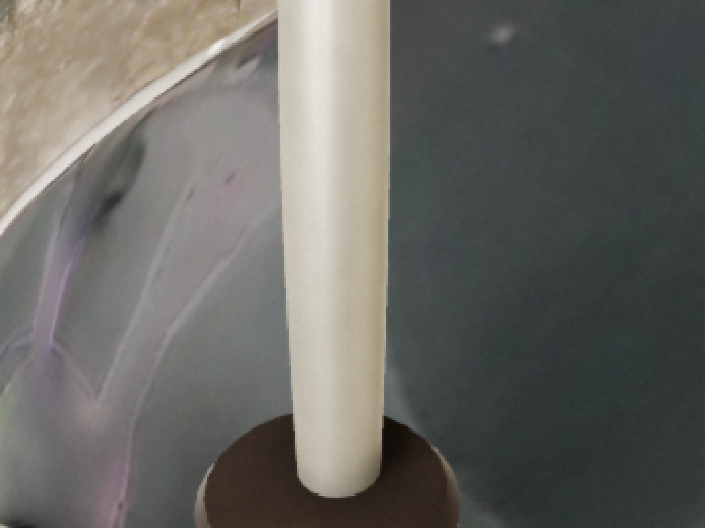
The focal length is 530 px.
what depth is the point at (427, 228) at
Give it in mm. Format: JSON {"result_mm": 164}
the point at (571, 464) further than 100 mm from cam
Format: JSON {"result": true}
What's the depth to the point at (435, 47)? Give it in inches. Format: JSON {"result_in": 7.1}
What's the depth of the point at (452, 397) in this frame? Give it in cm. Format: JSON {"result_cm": 15.5}
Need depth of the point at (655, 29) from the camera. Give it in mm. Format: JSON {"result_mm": 163}
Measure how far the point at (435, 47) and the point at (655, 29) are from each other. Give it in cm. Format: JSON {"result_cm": 8.3}
